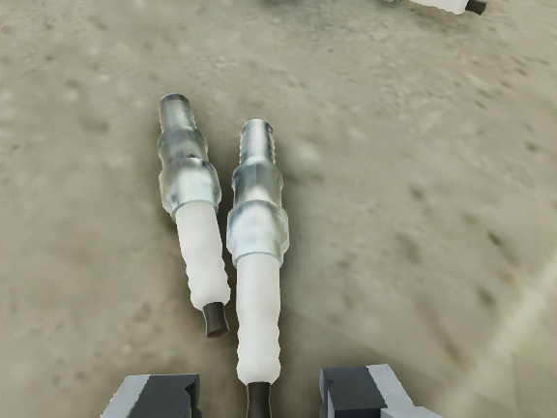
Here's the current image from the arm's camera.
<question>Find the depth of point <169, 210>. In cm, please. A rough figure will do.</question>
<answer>11</answer>
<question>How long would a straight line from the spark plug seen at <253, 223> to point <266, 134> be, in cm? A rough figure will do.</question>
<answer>4</answer>
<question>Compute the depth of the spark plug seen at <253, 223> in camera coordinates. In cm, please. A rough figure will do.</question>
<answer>10</answer>
